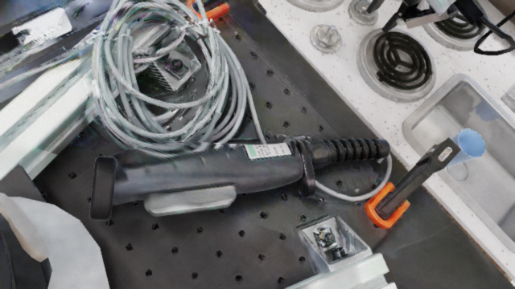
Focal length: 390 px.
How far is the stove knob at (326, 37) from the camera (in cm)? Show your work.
True size ≈ 3.5 cm
Opposite edges: (324, 26), (329, 47)
Size in pixels = √((329 − 324)² + (47 − 26)²) = 22 px
Distance from the camera = focal length × true size / size in pixels = 390 × 3.5 / 22 = 62.0 cm
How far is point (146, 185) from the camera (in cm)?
28.1
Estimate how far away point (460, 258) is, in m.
0.374
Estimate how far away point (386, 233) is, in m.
0.355
